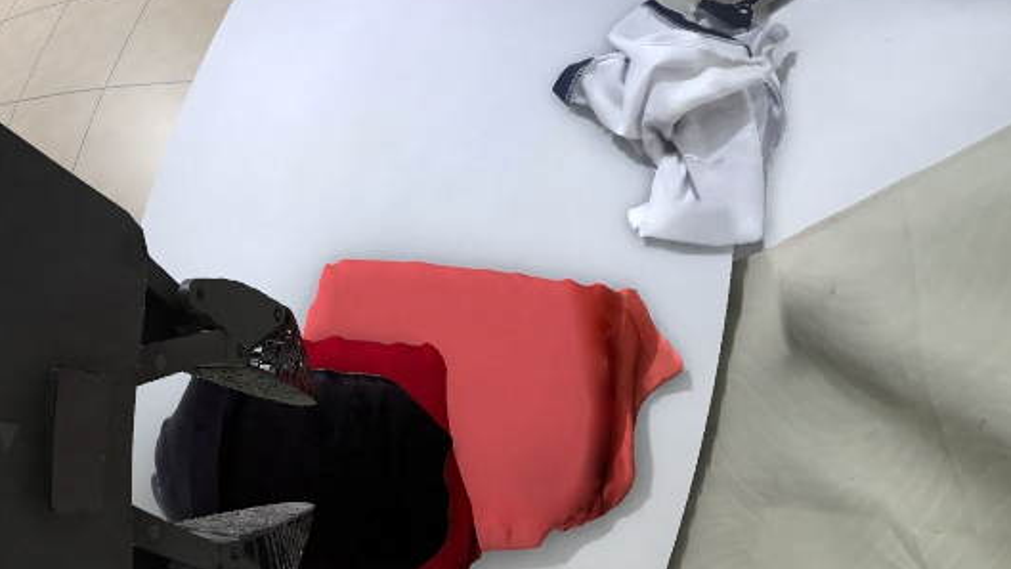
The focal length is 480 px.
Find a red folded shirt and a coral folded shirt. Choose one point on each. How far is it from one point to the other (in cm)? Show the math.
Red folded shirt: at (417, 371), depth ~ 27.2 cm
Coral folded shirt: at (559, 394), depth ~ 28.6 cm
Gap across the image ~ 8.5 cm
Depth gap = 28.6 - 27.2 = 1.4 cm
Distance = sqrt(gap across the image**2 + depth gap**2) = sqrt(8.5**2 + 1.4**2) = 8.6 cm
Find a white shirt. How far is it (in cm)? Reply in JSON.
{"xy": [713, 159], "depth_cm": 32.4}
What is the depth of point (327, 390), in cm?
24.3
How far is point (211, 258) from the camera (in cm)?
29.7
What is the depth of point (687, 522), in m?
0.34
